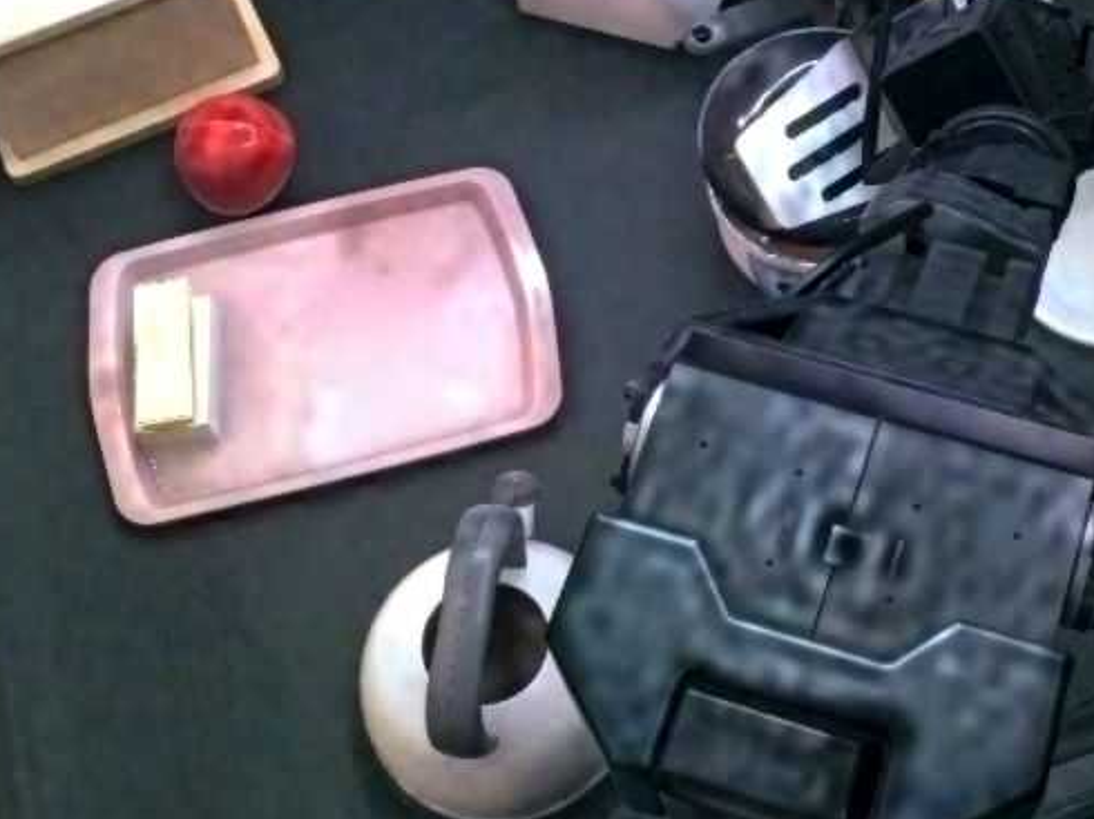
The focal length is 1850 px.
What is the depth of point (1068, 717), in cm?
81.9
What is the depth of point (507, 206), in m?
0.941
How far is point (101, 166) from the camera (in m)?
0.978
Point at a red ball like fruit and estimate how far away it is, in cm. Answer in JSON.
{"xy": [228, 166], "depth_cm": 91.6}
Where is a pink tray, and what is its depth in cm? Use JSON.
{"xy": [407, 284], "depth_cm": 93.3}
